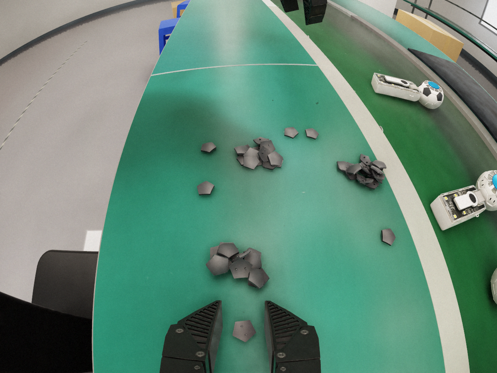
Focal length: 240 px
- Tell me whether point x=193, y=297 is above or below the gripper axis in the wrist view, and how far.
- 0.005 meters up
- What is point x=211, y=80's position relative to the fingertips, in the tool frame?
- 0.063 meters left, 0.300 meters up and 0.215 meters forward
- fingertips to point x=278, y=281, forward component along the gripper's axis only?
- 0.028 meters
- Before approaching point x=278, y=281, how far must I move horizontally and vertically to be lined up?
- 0.032 meters right and 0.019 meters up
- Which side would I find point x=193, y=297 on relative to my fingers, left or right?
- left
